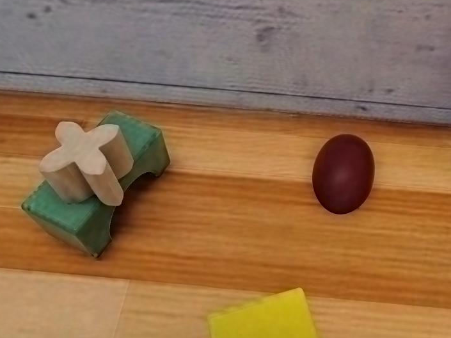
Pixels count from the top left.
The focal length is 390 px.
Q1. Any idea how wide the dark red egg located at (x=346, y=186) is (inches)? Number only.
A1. 1.3

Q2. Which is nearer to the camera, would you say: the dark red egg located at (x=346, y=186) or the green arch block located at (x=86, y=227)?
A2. green arch block

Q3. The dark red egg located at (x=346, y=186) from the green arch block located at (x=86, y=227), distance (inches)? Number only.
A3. 4.7

